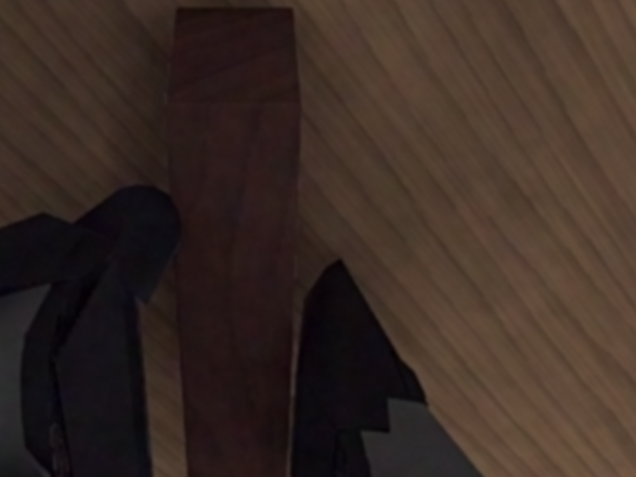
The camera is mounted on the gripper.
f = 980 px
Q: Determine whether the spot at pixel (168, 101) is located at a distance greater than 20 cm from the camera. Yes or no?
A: no
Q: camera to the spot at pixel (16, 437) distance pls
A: 8.8 cm
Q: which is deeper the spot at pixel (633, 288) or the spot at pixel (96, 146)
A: the spot at pixel (633, 288)
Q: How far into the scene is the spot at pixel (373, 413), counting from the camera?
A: 11.2 cm
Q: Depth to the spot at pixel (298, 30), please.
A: 11.9 cm
